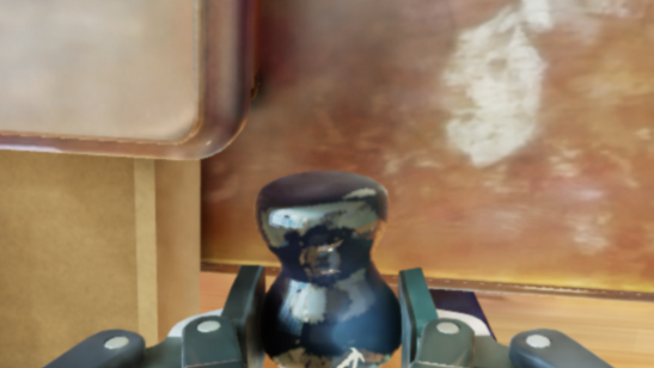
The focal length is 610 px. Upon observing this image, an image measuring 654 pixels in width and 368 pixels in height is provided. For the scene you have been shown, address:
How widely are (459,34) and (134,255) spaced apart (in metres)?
0.204

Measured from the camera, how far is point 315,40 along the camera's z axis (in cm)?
30.9

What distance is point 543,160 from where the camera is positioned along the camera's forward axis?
32.1 cm

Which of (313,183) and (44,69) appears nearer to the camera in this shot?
(313,183)

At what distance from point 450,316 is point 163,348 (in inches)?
2.75

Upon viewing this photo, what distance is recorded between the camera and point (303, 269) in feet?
0.520

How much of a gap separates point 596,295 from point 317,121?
187 mm

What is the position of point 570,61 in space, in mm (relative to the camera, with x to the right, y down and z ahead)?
(124, -62, 307)

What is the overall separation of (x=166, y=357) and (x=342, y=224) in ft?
0.169

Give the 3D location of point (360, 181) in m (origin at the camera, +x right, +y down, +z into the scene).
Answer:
(0.009, -0.001, 0.168)

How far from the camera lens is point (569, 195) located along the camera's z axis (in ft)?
1.067

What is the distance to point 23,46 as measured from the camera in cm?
19.4

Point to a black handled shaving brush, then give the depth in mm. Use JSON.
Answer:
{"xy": [349, 311], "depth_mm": 159}

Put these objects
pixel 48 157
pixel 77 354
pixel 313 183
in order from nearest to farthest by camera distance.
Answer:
pixel 77 354
pixel 313 183
pixel 48 157

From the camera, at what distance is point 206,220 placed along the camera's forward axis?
1.102 feet

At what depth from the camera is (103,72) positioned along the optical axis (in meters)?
0.195

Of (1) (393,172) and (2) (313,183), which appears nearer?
(2) (313,183)

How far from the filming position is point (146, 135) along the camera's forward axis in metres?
0.200
